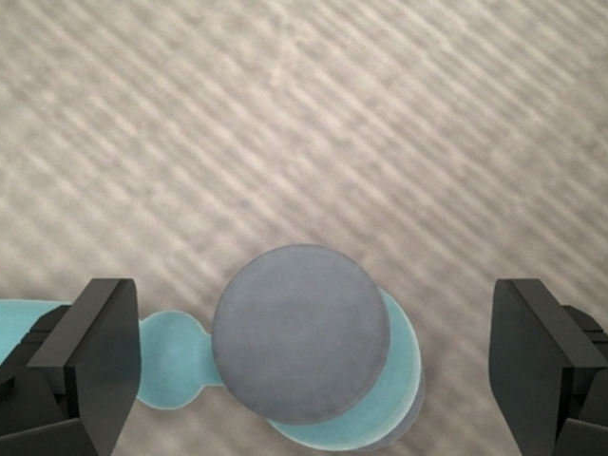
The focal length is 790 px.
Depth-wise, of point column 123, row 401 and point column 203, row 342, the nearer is point column 123, row 401.
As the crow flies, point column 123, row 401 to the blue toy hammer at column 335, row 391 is 3.6 centimeters.
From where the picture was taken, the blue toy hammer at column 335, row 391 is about 13.9 centimeters away.
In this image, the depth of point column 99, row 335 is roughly 11.7 centimeters.
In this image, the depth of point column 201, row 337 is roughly 18.2 centimeters.
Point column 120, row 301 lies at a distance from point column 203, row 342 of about 5.3 centimeters.
